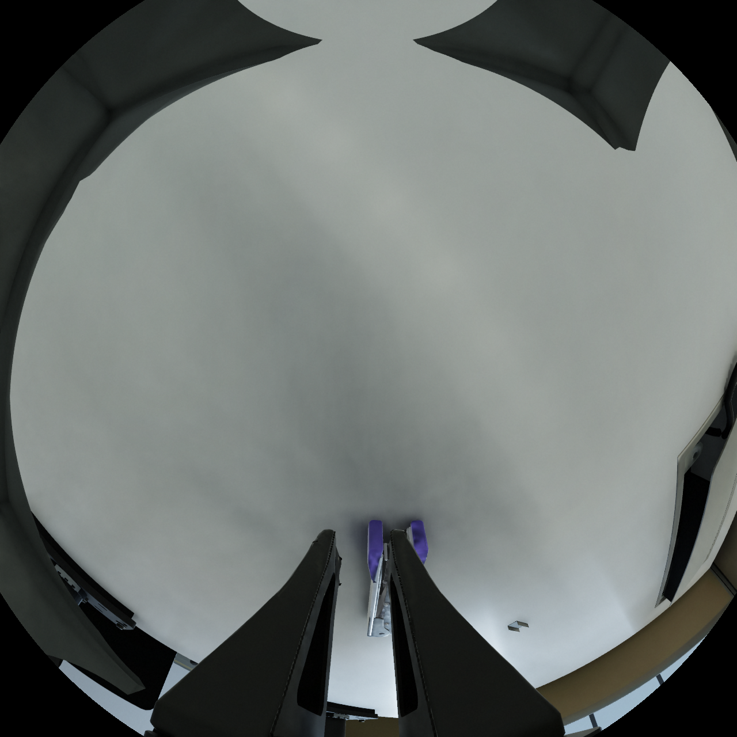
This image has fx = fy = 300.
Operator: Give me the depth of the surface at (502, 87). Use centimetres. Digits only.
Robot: 6
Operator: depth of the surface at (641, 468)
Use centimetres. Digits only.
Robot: 11
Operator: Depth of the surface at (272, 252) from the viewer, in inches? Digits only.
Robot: 3
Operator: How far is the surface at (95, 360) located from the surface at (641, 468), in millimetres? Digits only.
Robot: 286
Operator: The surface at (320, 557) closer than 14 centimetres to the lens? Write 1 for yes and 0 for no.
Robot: 1
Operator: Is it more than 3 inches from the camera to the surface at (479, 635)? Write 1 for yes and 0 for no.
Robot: 0
